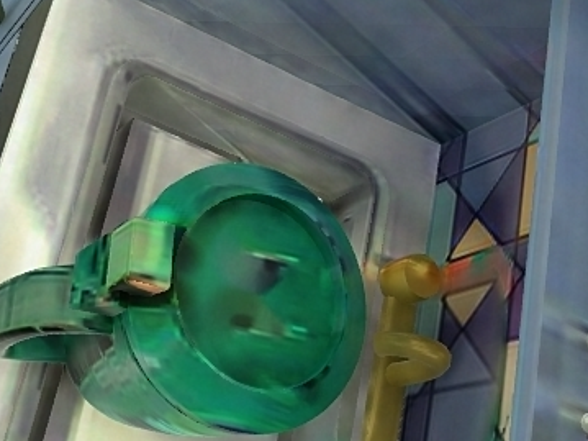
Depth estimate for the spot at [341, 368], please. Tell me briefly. Roughly 40.7 cm from the viewpoint.
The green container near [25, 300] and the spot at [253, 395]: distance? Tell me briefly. That's roughly 8.9 cm.
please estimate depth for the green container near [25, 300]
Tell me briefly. Maybe 38.7 cm.
